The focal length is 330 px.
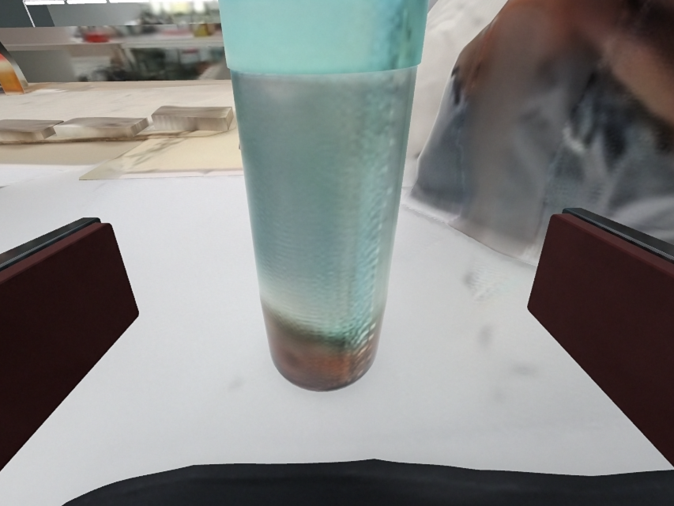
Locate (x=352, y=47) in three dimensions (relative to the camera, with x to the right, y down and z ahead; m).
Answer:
(0.004, -0.060, 0.097)

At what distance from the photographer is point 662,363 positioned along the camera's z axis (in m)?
0.046

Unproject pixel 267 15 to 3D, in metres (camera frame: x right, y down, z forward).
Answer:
(-0.020, -0.068, 0.095)

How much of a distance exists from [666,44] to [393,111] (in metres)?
0.207

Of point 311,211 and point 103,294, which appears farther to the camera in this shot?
point 311,211

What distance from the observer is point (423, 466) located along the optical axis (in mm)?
148

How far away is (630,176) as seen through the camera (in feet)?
0.706

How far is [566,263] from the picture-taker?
0.212 ft

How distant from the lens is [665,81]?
0.663ft

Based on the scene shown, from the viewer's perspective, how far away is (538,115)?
0.234 m

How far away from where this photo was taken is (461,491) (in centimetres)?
13.5

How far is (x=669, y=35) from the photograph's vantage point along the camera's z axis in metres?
0.199

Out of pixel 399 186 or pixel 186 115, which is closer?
pixel 399 186

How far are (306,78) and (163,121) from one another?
2.187 feet

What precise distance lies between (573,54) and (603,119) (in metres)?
0.046

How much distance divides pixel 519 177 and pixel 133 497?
31.0 cm

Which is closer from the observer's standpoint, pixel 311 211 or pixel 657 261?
pixel 657 261
